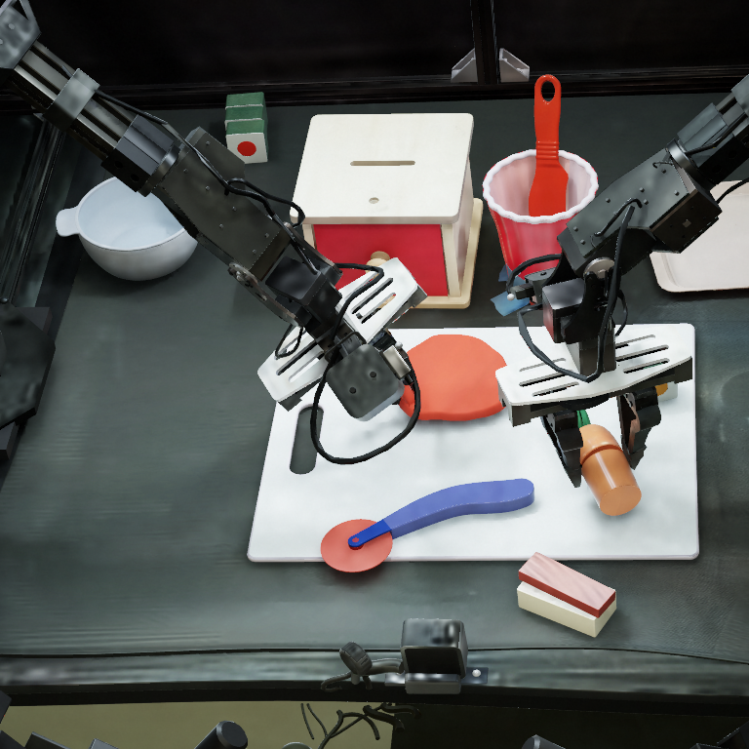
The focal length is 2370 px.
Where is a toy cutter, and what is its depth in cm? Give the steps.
Location: (341, 543)
Edges: (322, 557), (534, 486)
Apparent size = √((534 − 322)² + (557 − 486)²) = 224 px
True size ≈ 18.2 cm
Distance = focal length × true size / apparent size = 2370 × 18.2 / 224 = 192.6 cm
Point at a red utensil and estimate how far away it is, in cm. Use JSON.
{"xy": [542, 195], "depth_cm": 211.3}
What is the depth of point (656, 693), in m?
1.790
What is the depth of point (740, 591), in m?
1.853
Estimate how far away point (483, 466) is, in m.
1.975
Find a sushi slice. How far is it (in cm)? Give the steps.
Location: (245, 141)
Edges: (245, 121), (248, 163)
Apparent size = √((248 − 245)² + (163 − 121)²) = 42 px
True size ≈ 4.2 cm
Distance = focal length × true size / apparent size = 2370 × 4.2 / 42 = 237.0 cm
